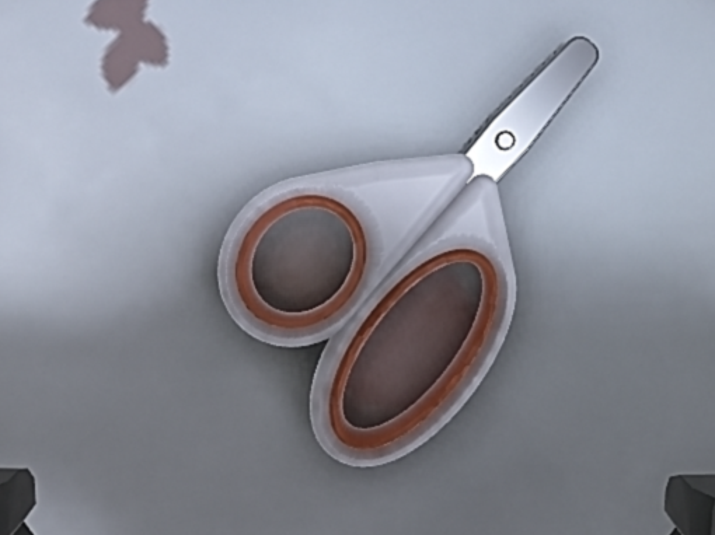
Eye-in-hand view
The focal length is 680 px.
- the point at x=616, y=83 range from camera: 0.137m.
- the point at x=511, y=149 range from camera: 0.133m.
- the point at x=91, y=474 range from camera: 0.148m.
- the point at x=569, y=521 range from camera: 0.144m.
